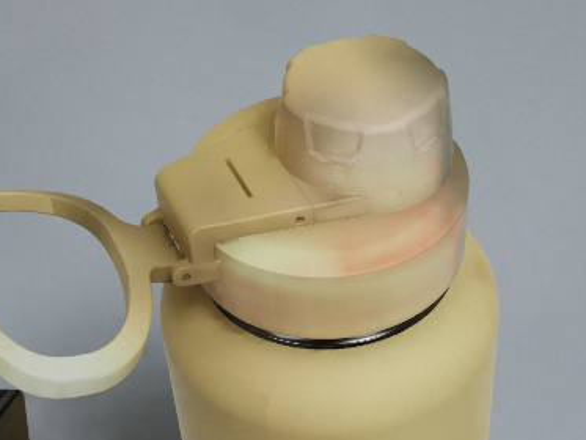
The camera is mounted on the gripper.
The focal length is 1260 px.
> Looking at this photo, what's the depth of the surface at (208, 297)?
about 31.8 cm
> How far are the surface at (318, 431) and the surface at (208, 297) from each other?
about 4.4 cm
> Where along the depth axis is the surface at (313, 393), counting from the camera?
about 30.0 cm
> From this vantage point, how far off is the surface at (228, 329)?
about 31.0 cm
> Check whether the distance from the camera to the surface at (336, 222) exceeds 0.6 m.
nope
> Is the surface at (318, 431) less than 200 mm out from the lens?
nope
